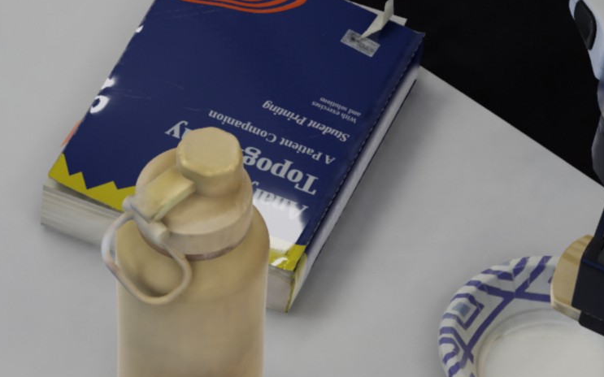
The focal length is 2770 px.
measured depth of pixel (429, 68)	3.0m
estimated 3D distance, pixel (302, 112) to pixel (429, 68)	1.1m
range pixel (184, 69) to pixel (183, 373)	0.3m
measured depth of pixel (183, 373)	1.7m
